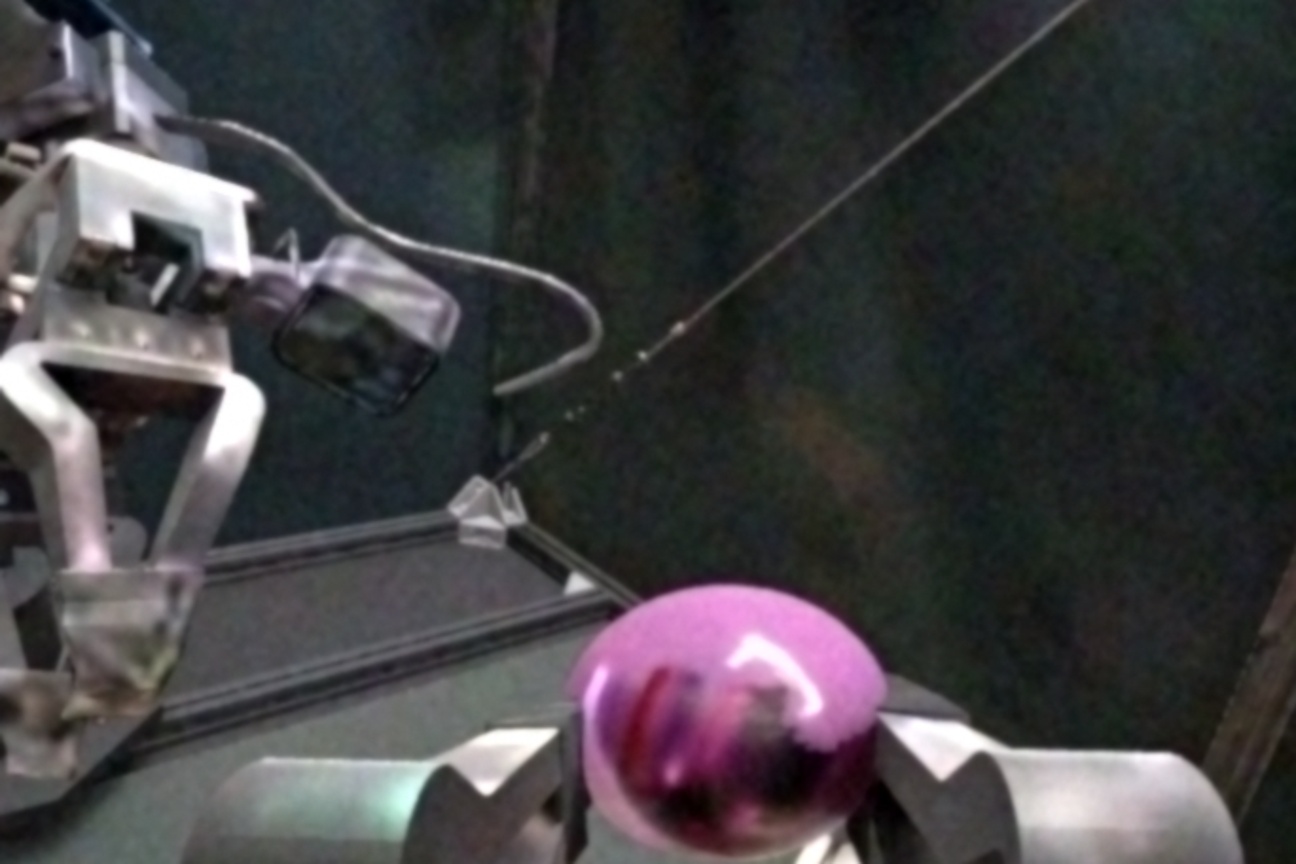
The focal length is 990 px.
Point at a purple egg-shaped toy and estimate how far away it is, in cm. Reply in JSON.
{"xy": [779, 745], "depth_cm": 12.2}
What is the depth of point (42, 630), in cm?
48.1
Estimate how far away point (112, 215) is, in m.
0.21
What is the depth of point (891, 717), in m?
0.13
